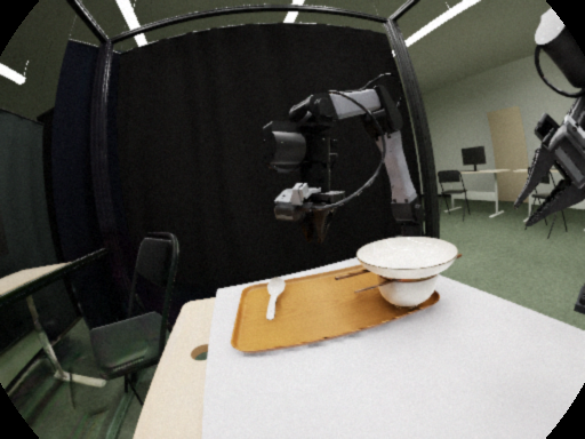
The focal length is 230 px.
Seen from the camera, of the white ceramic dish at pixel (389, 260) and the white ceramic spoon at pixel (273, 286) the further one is the white ceramic spoon.
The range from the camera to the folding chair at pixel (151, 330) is 72.1 cm.
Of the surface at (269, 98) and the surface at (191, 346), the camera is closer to the surface at (191, 346).
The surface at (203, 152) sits 123.6 cm from the camera.
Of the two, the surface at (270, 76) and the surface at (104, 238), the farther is the surface at (270, 76).
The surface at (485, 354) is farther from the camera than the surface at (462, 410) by 5.7 cm.
